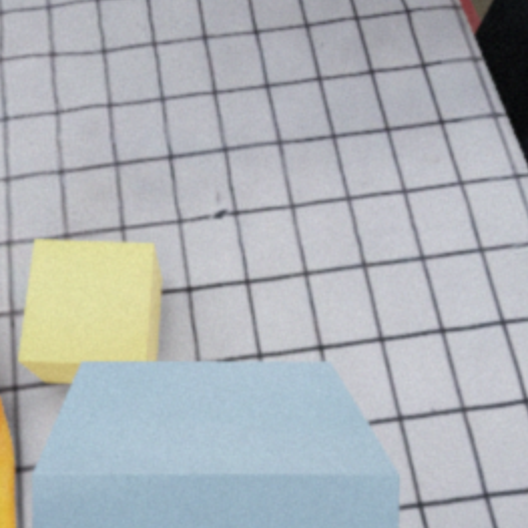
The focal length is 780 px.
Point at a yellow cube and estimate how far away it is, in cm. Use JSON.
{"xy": [103, 324], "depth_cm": 43.3}
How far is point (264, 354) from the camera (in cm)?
49.4
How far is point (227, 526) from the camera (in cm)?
14.9
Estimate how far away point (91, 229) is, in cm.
53.1
